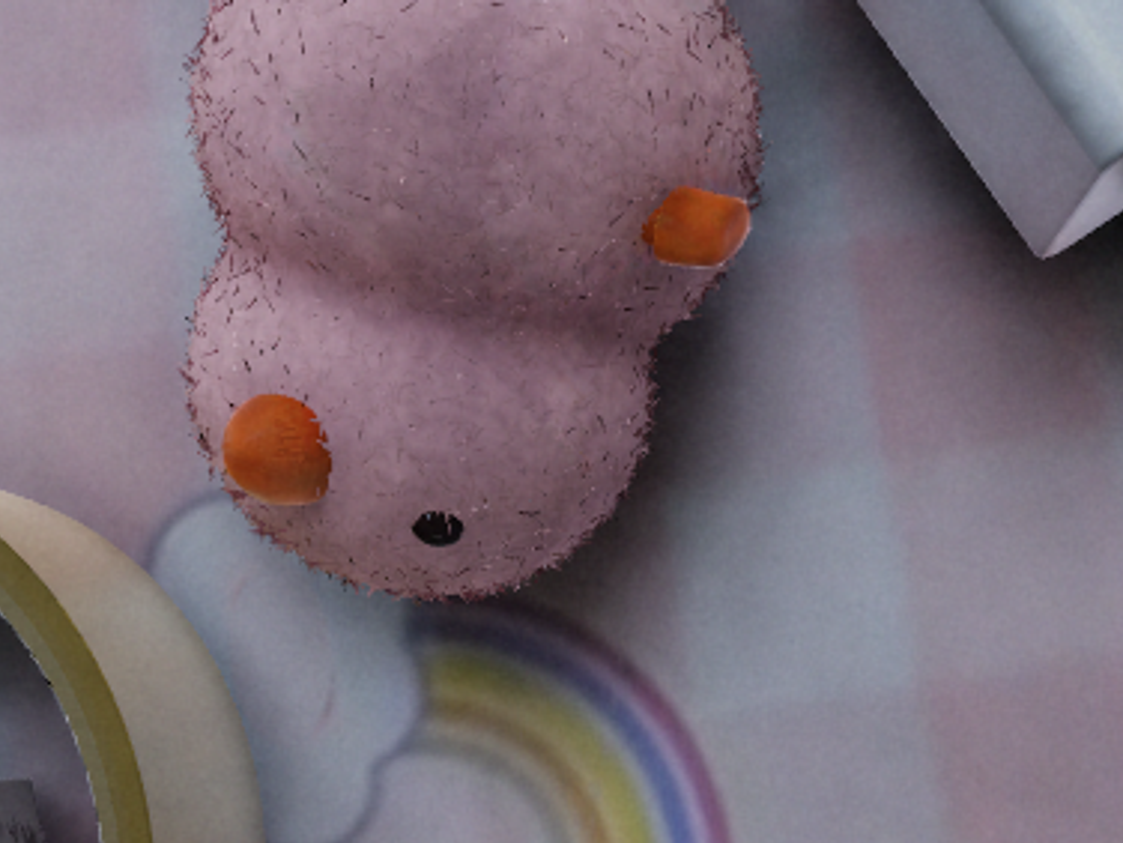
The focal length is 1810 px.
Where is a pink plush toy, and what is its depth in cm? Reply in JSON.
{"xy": [494, 213], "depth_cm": 15.9}
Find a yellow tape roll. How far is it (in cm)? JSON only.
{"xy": [117, 641], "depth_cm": 17.4}
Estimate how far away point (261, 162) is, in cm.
16.2
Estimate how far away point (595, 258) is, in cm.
16.5
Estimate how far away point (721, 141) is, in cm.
17.1
